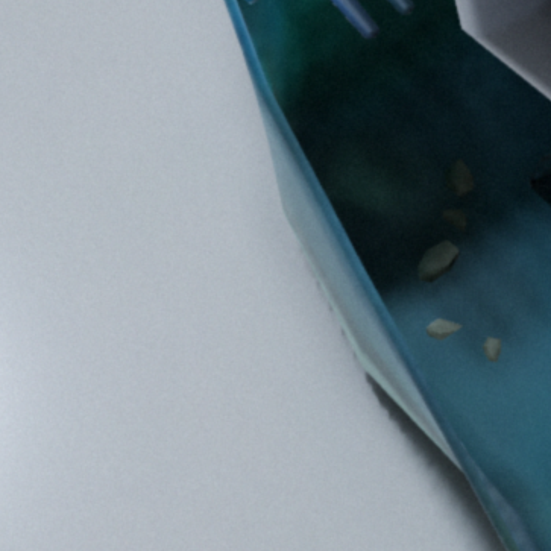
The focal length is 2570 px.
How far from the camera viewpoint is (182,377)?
0.538 metres

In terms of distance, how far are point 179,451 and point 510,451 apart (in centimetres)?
6.8

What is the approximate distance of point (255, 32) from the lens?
0.510m

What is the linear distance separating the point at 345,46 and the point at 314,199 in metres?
0.094

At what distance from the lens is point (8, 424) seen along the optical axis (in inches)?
21.06

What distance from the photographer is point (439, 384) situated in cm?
53.3

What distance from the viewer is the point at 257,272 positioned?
0.547 metres

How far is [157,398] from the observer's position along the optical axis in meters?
0.537

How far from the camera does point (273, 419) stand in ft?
1.753

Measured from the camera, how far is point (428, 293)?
1.776ft

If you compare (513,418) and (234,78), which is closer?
(513,418)

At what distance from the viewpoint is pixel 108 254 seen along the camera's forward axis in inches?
21.63

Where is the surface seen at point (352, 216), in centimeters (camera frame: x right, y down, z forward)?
(1.7, -1.3, 54.8)

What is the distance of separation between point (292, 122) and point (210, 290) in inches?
1.58

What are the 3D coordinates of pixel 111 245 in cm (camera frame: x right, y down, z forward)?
(-3.5, -0.6, 55.0)

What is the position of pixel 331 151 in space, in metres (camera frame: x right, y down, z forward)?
(0.012, -0.027, 0.554)

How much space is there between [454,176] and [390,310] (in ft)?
0.107

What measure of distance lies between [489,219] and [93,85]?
92 millimetres

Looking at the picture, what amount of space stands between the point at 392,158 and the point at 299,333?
4.4cm
